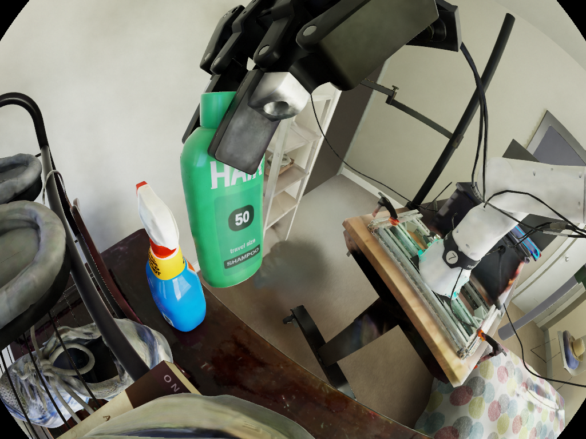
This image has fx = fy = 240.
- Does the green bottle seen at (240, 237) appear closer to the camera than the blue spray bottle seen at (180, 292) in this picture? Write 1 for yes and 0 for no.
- 1
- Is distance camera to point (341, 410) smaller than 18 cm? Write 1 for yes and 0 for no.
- 0
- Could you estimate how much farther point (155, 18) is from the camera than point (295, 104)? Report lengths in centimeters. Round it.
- 30 cm
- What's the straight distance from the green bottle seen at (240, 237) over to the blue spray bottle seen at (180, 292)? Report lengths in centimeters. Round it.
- 26 cm
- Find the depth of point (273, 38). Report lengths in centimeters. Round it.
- 7 cm
